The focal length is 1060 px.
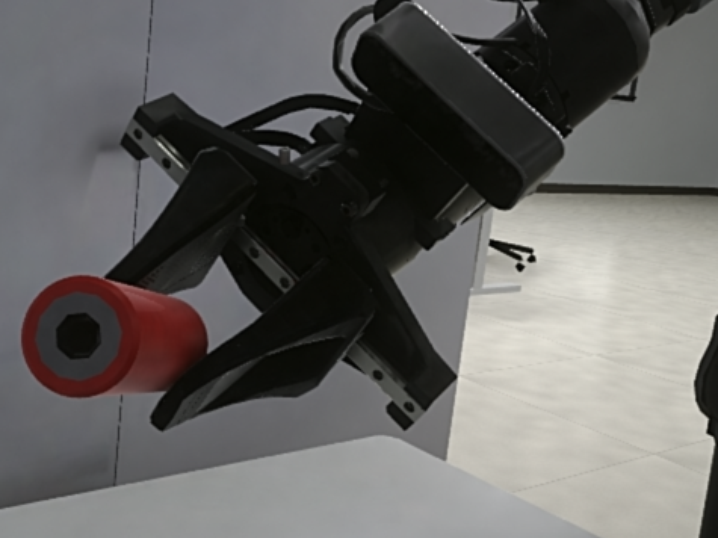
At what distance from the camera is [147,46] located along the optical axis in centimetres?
67.5

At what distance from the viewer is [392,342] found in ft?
1.20

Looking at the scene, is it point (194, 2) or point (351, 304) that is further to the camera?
point (194, 2)

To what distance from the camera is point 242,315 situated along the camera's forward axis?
792mm

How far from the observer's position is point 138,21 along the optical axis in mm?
666

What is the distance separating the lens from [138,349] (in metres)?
0.26

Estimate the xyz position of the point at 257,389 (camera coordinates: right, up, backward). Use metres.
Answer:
(-0.033, -0.039, -0.347)

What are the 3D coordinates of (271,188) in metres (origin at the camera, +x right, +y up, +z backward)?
(-0.030, 0.028, -0.366)

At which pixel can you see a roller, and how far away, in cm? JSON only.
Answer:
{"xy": [59, 331], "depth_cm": 25.8}

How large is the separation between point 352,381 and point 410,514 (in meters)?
0.24

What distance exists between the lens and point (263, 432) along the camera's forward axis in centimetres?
83.8

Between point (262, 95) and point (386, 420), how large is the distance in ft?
1.13

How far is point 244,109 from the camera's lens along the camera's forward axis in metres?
0.75

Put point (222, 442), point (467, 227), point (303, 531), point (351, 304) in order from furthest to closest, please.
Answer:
point (467, 227), point (222, 442), point (303, 531), point (351, 304)

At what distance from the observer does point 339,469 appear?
2.419 ft

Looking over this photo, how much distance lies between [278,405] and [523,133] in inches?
21.60

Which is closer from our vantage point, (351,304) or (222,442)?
(351,304)

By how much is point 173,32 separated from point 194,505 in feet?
0.99
